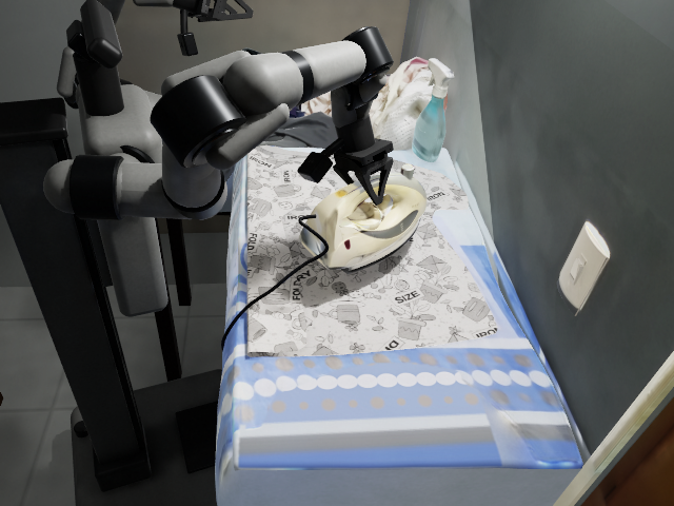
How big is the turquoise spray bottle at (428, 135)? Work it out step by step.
Physical size ≈ 14.8 cm
Opposite edges: (424, 161), (436, 98)
Size in the image = √((436 - 424)² + (161 - 98)²) = 64 px
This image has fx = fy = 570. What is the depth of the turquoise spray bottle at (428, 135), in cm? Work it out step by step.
Depth = focal length · physical size / size in the image = 570 · 14.8 / 64 = 131.8 cm
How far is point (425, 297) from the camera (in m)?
1.00
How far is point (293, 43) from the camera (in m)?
1.72
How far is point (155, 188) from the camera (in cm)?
82.2
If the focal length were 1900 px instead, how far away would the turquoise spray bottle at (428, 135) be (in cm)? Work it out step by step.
Depth = focal length · physical size / size in the image = 1900 · 14.8 / 64 = 439.4 cm
